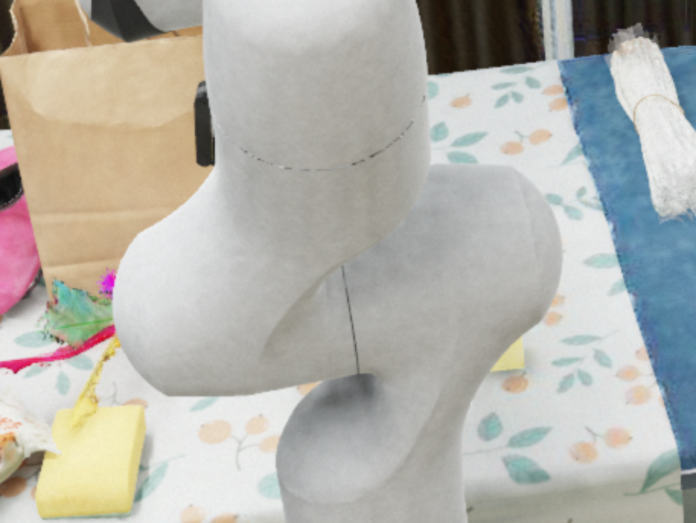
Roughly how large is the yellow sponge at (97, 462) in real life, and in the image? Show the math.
Physical span ≈ 7.0 cm
Endpoints: (43, 462), (140, 462)
Span in pixels = 140 - 43 = 97 px
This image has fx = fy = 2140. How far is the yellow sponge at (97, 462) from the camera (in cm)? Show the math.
Depth = focal length · physical span / span in pixels = 2140 · 7.0 / 97 = 154.4 cm
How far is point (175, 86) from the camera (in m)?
1.672
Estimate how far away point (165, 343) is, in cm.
116.7
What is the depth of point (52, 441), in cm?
159.5
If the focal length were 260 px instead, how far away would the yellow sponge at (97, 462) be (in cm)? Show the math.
Depth = focal length · physical span / span in pixels = 260 · 7.0 / 97 = 18.8 cm
